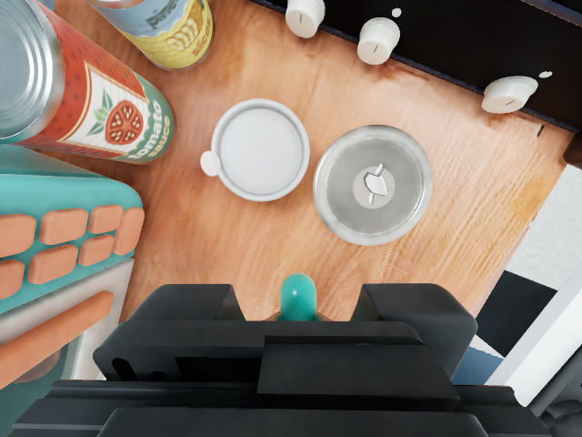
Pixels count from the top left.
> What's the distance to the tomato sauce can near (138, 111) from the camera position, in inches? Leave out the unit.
4.9
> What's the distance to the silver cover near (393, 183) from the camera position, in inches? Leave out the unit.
6.5
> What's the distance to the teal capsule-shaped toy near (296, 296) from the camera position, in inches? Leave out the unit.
4.9
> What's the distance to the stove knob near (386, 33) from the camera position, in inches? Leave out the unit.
4.9
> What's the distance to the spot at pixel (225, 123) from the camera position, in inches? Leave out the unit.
5.1
